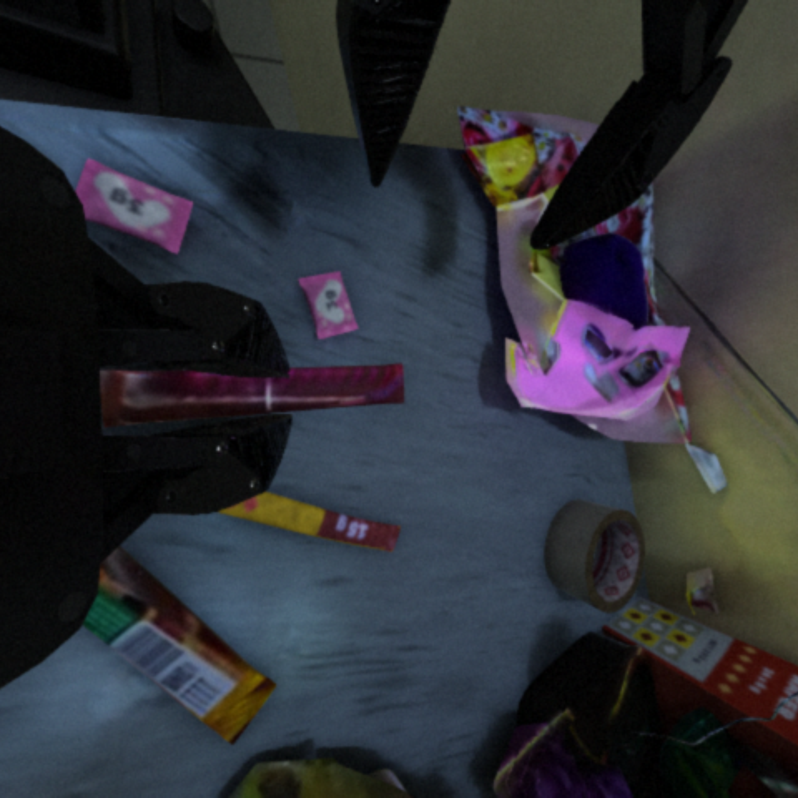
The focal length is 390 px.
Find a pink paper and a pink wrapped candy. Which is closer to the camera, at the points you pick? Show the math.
Pink paper: pixel (581, 378), depth ~ 32.7 cm
Pink wrapped candy: pixel (122, 203), depth ~ 19.4 cm
Compare the depths: 19.4 < 32.7
Answer: pink wrapped candy
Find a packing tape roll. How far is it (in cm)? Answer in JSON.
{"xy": [569, 549], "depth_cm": 34.6}
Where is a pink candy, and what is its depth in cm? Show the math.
Pixel: (334, 296)
Edges: (318, 274), (337, 334)
Apparent size = sqrt((337 - 318)**2 + (334 - 274)**2) = 63 px
Actual size ~ 4.0 cm
Distance = focal length * actual size / apparent size = 390 * 4.0 / 63 = 24.8 cm
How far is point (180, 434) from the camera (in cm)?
12.8
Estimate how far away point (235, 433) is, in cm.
13.2
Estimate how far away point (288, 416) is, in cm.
18.4
